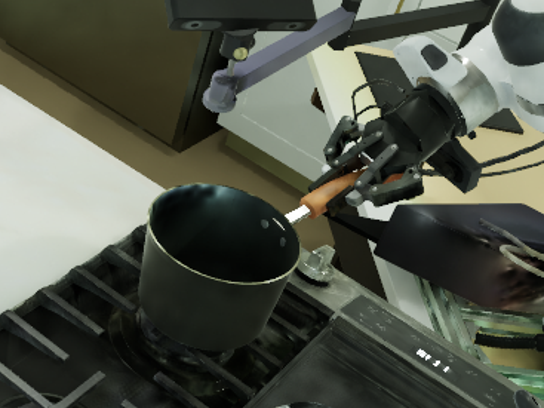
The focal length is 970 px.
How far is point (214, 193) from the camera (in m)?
1.109
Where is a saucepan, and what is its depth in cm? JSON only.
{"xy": [206, 298], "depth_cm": 99.0}
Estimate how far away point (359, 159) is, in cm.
112.1
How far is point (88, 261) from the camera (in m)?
1.145
